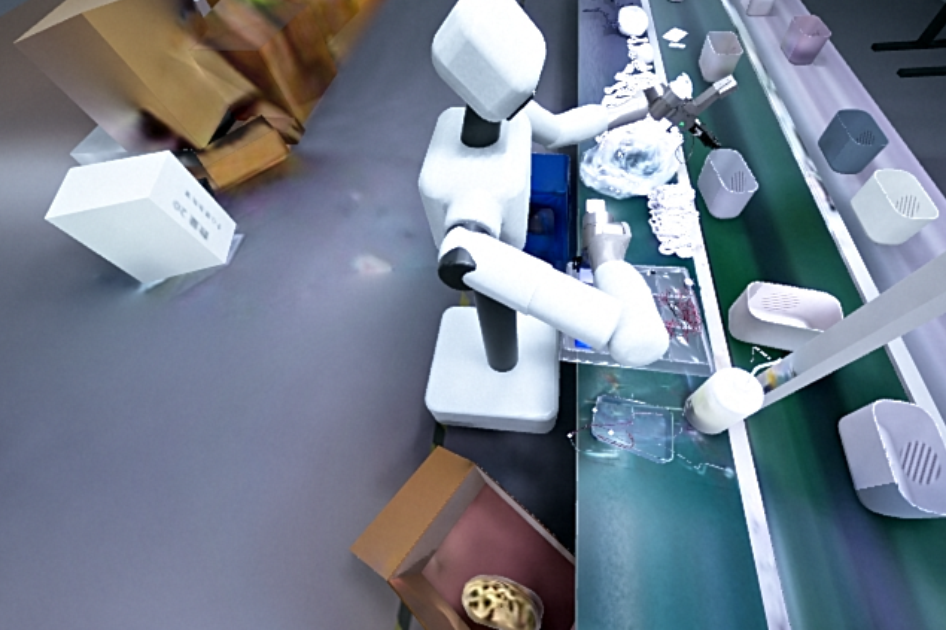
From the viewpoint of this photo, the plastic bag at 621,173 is 51.0 inches away.
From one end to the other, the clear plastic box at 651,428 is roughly 7.5 inches.
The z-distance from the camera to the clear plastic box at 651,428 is 35.3 inches.
